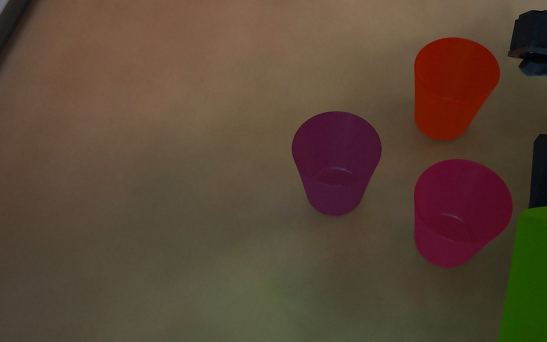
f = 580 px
What depth would a depth sensor at the camera report for the purple cup at [333, 187] (millimetres)? 491 mm.
Find the depth of the pink cup at [472, 198]. (in millimetres) 522 mm.
Which is nearer to the camera, would you say: pixel [533, 201] or pixel [526, 47]? Pixel [526, 47].
distance camera pixel [514, 38]
(in millimetres) 331 mm.
